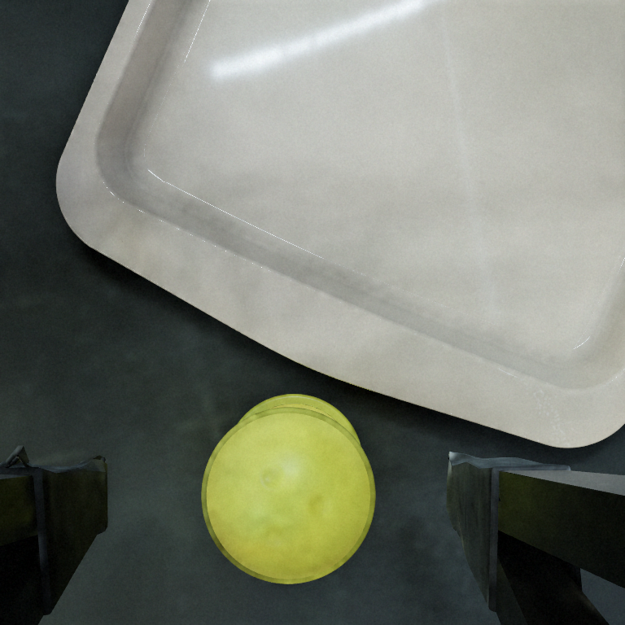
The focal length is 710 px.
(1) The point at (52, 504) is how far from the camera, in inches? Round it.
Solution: around 5 in
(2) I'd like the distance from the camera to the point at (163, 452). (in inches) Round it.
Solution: around 7 in
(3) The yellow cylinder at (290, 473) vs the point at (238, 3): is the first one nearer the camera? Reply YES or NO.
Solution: YES
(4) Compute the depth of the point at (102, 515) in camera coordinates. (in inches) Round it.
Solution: around 5 in
